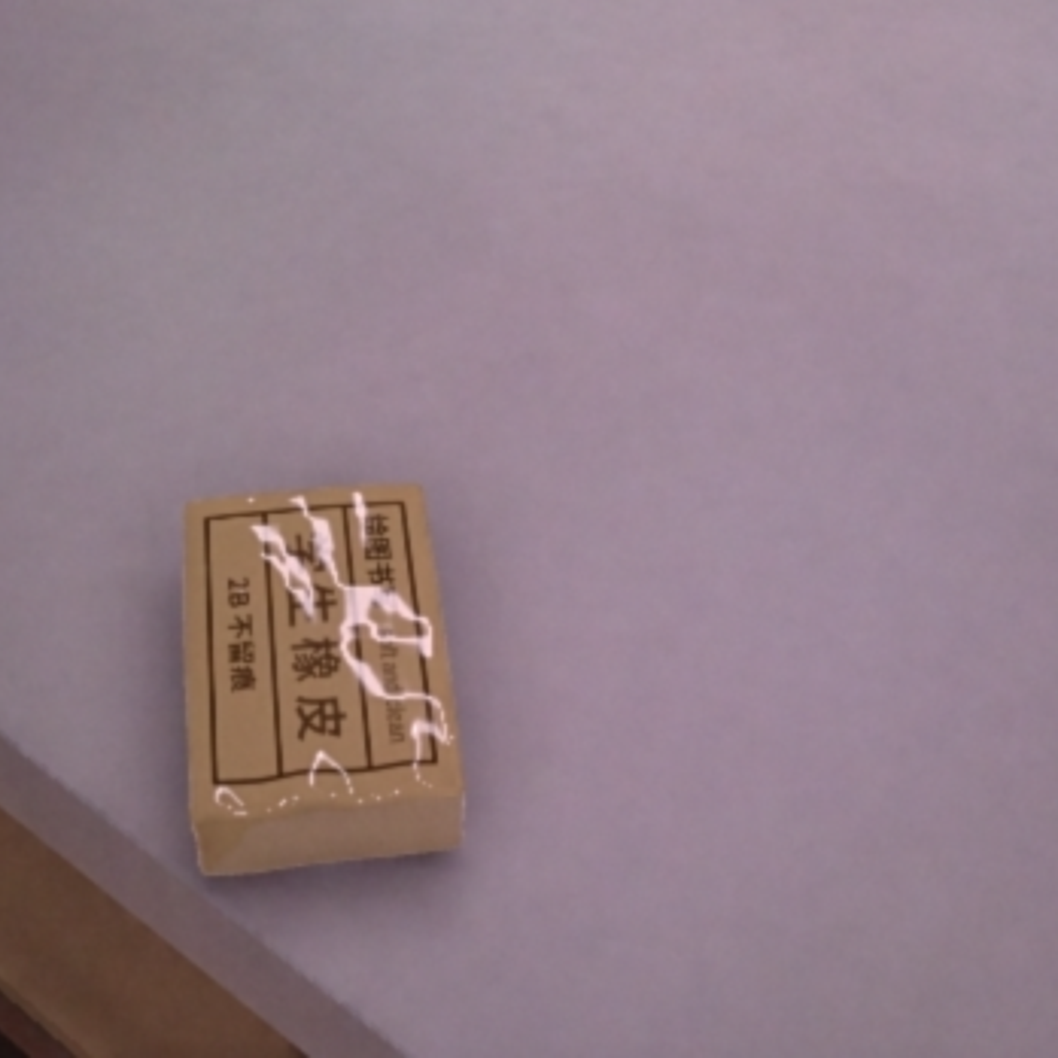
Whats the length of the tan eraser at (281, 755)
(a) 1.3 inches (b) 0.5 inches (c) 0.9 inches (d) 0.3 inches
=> (a)
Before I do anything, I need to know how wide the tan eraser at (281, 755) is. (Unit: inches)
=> 0.9 inches
